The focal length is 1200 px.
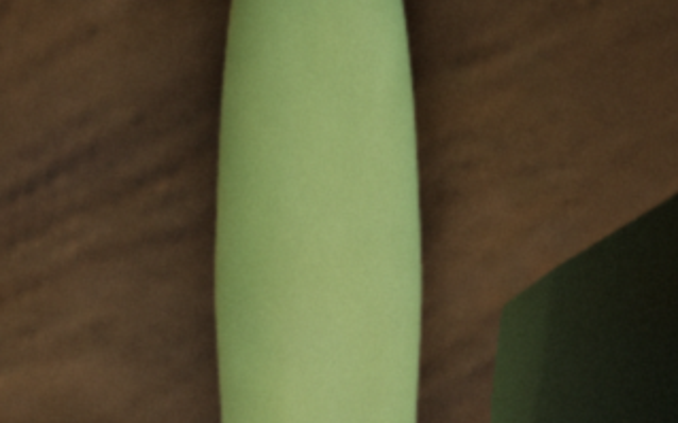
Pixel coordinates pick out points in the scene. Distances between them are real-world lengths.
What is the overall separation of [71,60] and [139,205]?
18 mm

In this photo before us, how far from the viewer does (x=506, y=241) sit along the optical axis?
0.13m

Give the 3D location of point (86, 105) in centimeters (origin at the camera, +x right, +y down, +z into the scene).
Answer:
(-2.6, -1.1, 12.2)

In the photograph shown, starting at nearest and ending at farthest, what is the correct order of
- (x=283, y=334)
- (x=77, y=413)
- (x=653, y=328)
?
(x=653, y=328), (x=283, y=334), (x=77, y=413)

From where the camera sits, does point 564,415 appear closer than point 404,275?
Yes

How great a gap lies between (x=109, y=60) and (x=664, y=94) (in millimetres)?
56

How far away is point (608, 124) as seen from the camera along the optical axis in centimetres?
12.5

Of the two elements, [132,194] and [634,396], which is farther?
[132,194]

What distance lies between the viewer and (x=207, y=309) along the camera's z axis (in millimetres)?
135

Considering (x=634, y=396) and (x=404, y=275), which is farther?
(x=404, y=275)

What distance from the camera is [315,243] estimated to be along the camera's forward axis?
0.369ft

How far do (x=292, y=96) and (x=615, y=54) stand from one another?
0.04 metres

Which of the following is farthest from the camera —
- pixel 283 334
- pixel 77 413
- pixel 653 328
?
pixel 77 413

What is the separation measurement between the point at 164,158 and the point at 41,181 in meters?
0.01

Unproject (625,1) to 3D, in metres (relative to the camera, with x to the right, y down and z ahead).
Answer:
(0.028, -0.020, 0.118)

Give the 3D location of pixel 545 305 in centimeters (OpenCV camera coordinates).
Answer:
(1.3, 0.6, 7.7)

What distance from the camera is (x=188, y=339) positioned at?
0.448 ft

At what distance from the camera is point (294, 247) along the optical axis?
4.43 inches

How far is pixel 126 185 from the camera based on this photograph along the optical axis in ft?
0.41

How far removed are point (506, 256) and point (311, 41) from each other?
0.04 meters

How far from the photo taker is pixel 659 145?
12.6 centimetres

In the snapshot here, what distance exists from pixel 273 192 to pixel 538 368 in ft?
0.13

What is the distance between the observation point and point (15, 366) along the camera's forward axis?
0.452ft
